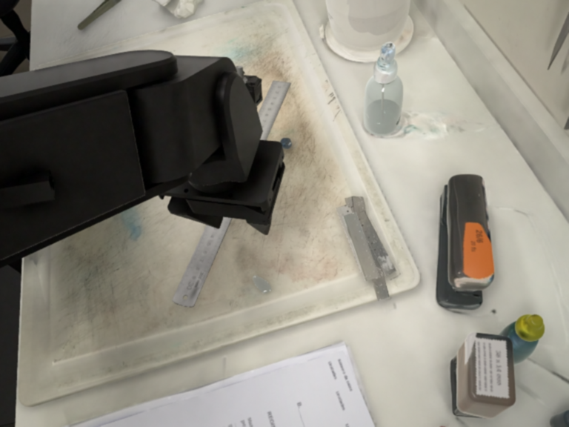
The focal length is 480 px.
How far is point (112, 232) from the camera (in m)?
0.548
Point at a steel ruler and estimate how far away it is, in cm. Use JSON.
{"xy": [196, 270], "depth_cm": 50.6}
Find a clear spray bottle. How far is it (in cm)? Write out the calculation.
Position in the image: (379, 109)
Edge pixels: (363, 106), (402, 106)
Apparent span = 402 − 363 = 39 px
True span ≈ 4.3 cm
Distance = focal length × true span ÷ apparent span = 480 × 4.3 ÷ 39 = 52.9 cm
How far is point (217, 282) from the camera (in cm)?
49.7
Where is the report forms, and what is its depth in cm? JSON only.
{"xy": [96, 423], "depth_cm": 44.4}
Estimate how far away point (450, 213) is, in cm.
45.5
